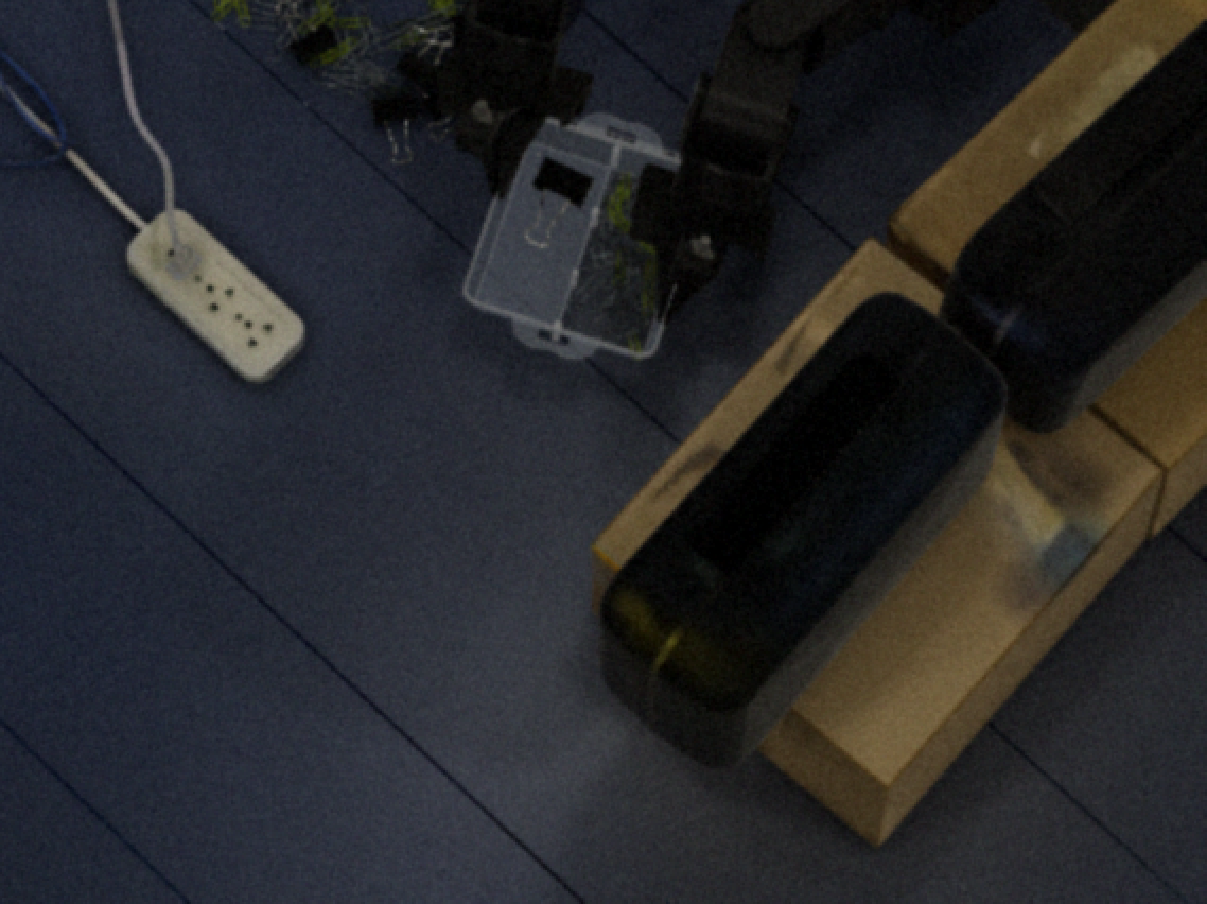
So how long's the black case at (934, 429)? Answer: 0.3 meters
The white power strip at (249, 340) is how far from the black case at (934, 429)? Answer: 0.6 meters
How far off is the clear plastic divided box at (588, 149) from whoever took this picture? Answer: 4.4 meters
distance camera the black case at (934, 429) Answer: 3.9 meters
